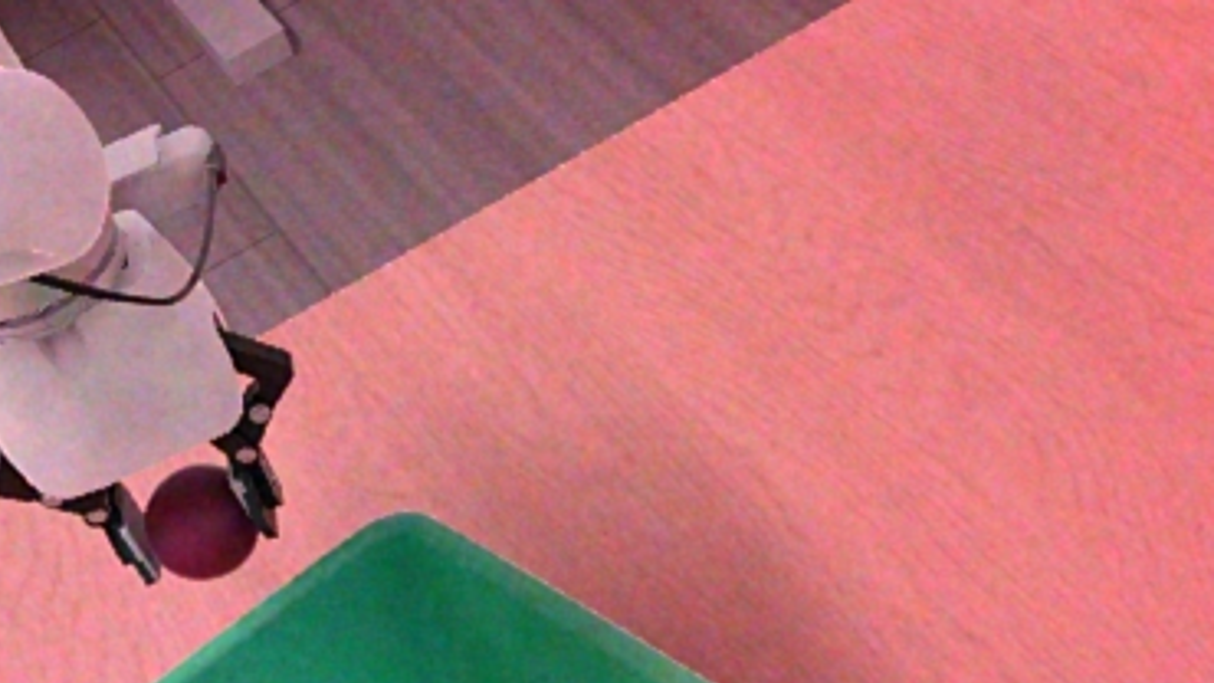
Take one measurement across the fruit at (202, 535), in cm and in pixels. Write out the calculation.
Real size ≈ 5.2 cm
Edges: (170, 476), (224, 577)
Apparent size = sqrt((224 - 170)^2 + (577 - 476)^2) = 115 px
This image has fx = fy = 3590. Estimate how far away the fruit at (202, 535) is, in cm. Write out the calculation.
Distance = focal length * real size / apparent size = 3590 * 5.2 / 115 = 162.3 cm
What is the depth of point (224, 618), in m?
1.79
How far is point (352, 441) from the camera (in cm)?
185.9
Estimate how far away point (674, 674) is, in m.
1.41
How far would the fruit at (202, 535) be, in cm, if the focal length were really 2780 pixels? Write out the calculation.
Distance = focal length * real size / apparent size = 2780 * 5.2 / 115 = 125.7 cm
